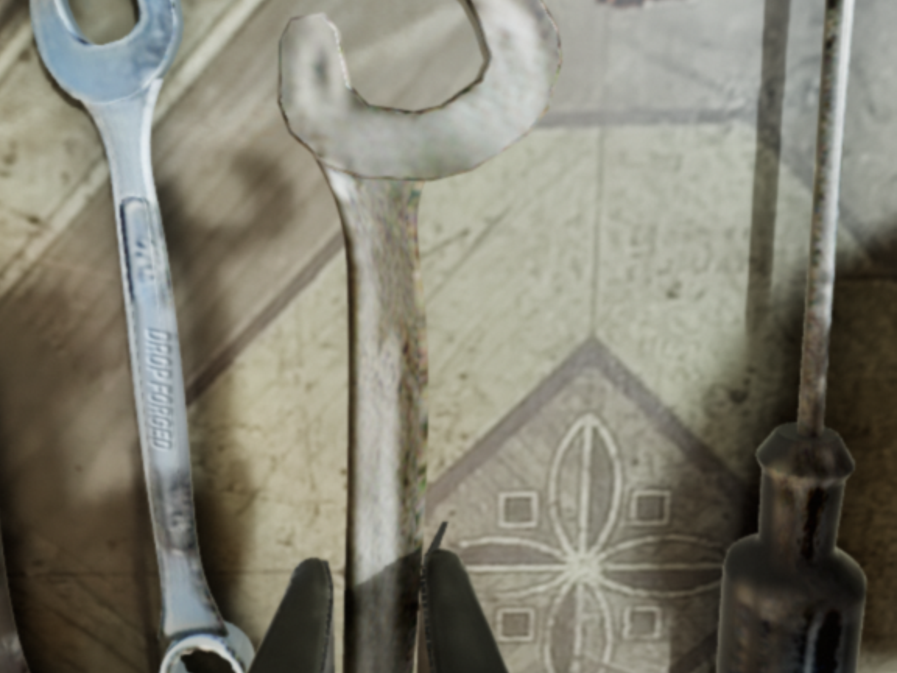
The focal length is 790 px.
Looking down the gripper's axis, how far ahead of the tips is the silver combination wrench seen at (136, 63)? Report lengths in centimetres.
10
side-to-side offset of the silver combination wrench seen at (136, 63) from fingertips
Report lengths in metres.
left: 0.05
